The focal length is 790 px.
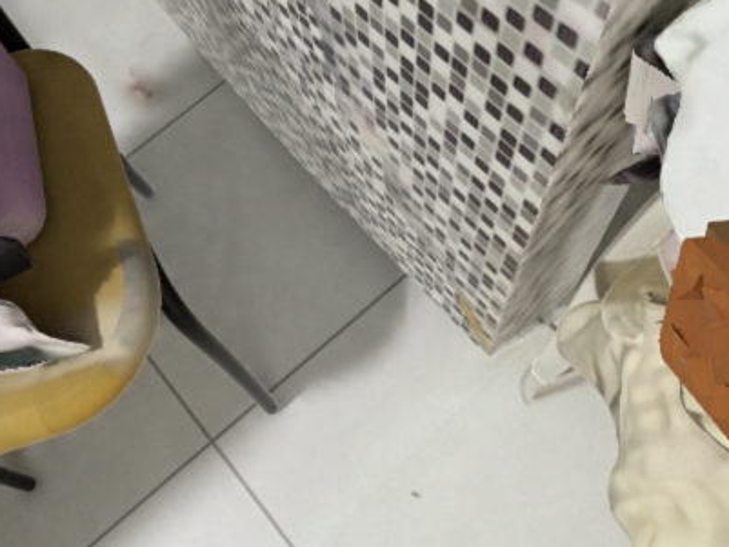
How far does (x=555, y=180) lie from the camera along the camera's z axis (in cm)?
60.7

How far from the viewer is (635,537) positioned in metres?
0.67

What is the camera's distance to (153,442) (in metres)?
1.08

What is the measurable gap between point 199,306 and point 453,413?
388mm

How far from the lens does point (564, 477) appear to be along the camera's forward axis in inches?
41.00

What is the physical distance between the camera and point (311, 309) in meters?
1.13

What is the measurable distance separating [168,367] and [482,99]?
27.36 inches

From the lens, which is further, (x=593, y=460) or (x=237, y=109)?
(x=237, y=109)

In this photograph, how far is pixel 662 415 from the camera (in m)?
0.64

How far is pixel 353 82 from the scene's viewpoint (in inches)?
29.83

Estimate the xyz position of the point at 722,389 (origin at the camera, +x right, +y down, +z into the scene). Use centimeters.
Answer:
(2.7, 0.9, 6.4)

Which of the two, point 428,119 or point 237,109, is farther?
point 237,109

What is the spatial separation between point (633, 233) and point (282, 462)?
56.7cm

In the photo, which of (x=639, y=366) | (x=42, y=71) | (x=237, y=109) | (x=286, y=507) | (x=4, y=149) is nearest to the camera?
(x=4, y=149)

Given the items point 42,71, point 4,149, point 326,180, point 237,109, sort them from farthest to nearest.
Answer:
1. point 237,109
2. point 326,180
3. point 42,71
4. point 4,149

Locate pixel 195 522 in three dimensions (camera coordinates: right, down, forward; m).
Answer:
(-0.224, 0.328, 1.043)

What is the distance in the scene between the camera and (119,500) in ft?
3.46

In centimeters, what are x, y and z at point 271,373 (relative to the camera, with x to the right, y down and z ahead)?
(-13.1, 13.9, 110.2)

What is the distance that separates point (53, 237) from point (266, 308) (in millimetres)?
517

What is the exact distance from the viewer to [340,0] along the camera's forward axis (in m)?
0.65

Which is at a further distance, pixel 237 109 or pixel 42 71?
pixel 237 109

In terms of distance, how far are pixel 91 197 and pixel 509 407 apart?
642 mm

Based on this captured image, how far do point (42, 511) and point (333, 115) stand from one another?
668 mm
